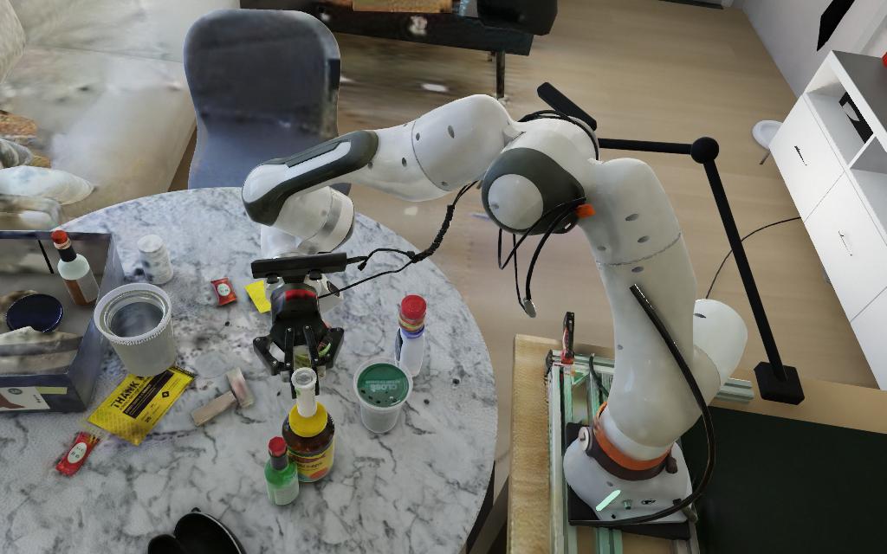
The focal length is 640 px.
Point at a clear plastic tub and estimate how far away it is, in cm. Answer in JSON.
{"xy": [149, 360], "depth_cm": 108.1}
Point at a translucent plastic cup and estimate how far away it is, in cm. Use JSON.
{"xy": [373, 406], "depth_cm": 102.6}
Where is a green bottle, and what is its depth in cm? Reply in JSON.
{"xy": [285, 468], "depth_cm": 94.9}
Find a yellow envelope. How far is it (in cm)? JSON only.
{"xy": [136, 405], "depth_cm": 109.9}
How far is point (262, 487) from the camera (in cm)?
103.9
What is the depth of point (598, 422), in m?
0.984
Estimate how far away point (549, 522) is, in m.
1.090
